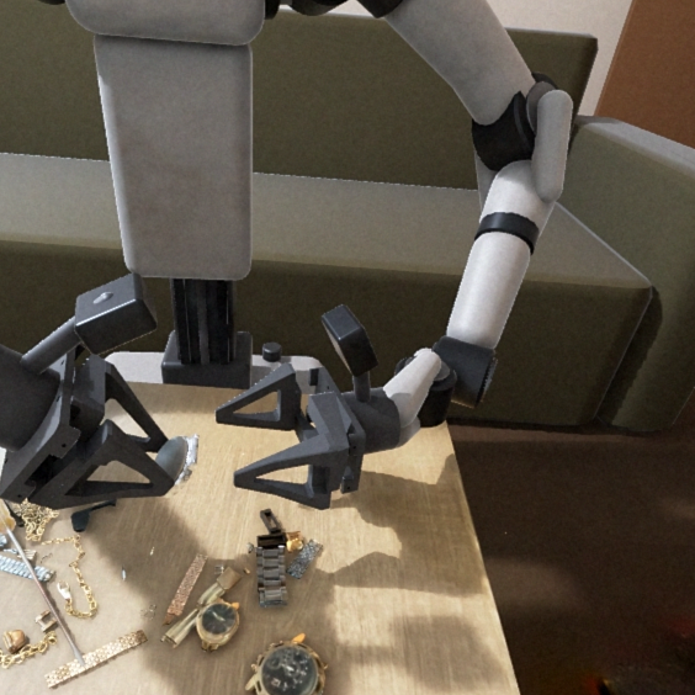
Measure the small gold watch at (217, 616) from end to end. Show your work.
Real size ~ 3.6 cm
Opposite edges: (217, 598), (217, 647)
Size in the image = 647 - 598 = 49 px
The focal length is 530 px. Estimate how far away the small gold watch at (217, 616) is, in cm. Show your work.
Depth = focal length * real size / size in the image = 530 * 3.6 / 49 = 38.9 cm
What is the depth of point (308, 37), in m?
1.390
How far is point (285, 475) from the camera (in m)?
0.526
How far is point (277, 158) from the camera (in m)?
1.567
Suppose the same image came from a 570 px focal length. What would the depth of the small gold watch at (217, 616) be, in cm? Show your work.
Depth = focal length * real size / size in the image = 570 * 3.6 / 49 = 41.9 cm
